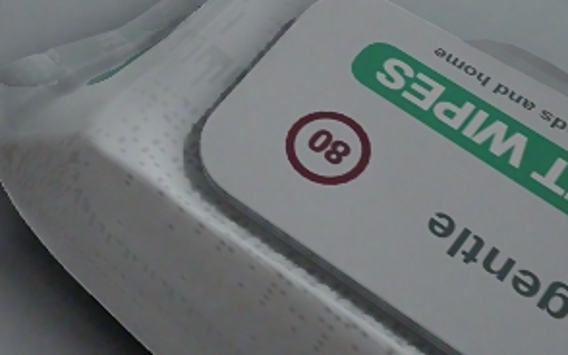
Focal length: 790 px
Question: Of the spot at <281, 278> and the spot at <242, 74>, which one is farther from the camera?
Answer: The spot at <242, 74>.

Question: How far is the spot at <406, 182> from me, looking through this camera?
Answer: Around 0.164 meters.

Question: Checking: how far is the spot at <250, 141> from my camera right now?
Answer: Around 0.167 meters.

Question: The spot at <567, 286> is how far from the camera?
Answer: Around 0.156 meters.

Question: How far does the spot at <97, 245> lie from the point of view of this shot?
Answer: Around 0.174 meters.

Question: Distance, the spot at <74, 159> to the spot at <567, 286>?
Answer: Around 0.102 meters.

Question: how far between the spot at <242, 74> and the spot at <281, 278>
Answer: Around 0.051 meters.

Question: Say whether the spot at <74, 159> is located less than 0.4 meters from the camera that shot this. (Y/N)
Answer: Y.

